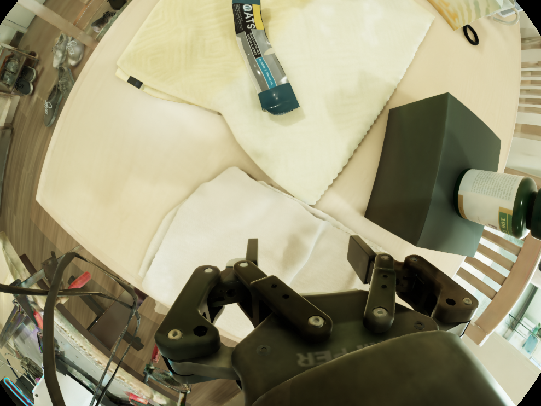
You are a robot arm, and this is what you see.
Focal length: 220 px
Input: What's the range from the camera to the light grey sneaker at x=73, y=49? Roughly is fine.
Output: 0.70 metres
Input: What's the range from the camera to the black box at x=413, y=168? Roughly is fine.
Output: 0.19 metres
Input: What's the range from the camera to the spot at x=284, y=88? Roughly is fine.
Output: 0.21 metres
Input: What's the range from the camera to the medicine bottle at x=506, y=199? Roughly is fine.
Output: 0.10 metres
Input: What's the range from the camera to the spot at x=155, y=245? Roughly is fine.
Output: 0.25 metres
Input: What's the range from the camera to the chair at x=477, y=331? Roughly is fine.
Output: 0.29 metres
